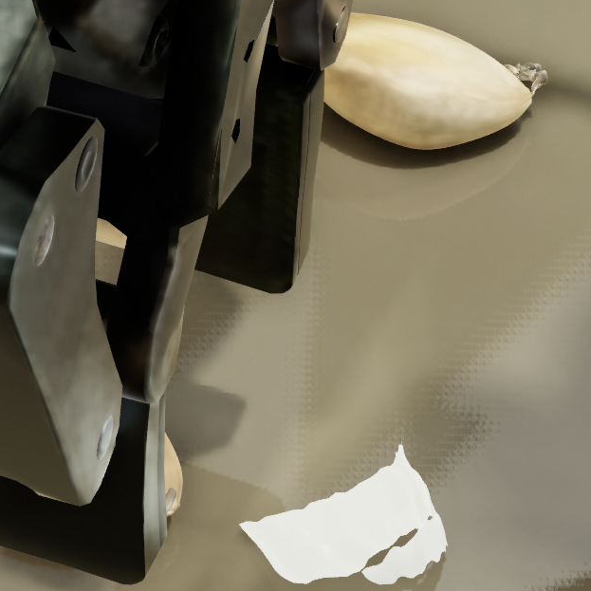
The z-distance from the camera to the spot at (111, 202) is 14.1 in.
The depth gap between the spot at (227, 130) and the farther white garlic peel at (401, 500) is 3.5 in.
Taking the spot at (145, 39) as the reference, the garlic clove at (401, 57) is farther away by 5.6 in.
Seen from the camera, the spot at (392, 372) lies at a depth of 18.2 in.
